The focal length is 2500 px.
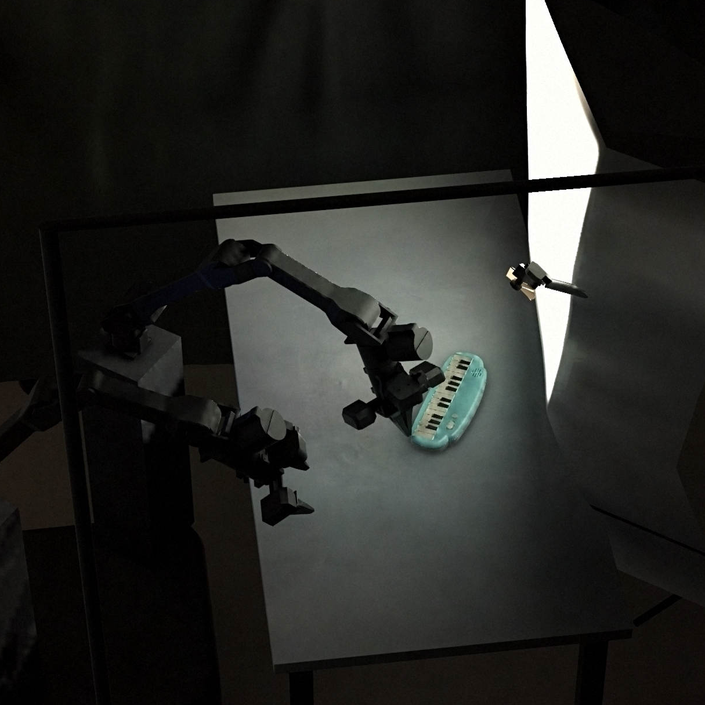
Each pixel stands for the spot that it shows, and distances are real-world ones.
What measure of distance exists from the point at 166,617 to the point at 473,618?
87.5 centimetres

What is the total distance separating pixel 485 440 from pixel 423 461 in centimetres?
12.2

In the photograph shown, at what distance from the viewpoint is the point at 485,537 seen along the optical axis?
13.966ft

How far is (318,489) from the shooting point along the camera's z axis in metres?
4.341

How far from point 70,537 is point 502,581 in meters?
1.114

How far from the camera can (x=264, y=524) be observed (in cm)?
428.2

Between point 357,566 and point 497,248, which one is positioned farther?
point 497,248

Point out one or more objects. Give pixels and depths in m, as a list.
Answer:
- light blue toy keyboard [444,407]: 4.454 m

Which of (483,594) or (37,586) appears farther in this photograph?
(37,586)

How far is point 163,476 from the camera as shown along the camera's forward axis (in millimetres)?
4777

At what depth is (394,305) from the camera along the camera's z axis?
15.363 ft

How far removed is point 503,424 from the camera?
4.454 m

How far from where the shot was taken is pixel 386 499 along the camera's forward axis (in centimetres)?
432.3

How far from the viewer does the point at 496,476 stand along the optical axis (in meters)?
4.362

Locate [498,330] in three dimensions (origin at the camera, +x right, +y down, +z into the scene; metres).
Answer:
(0.271, -0.041, 4.631)

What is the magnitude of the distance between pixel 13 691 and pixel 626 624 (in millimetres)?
1170

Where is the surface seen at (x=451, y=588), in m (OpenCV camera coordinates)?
(0.165, 0.395, 4.174)

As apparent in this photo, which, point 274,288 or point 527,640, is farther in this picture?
point 274,288
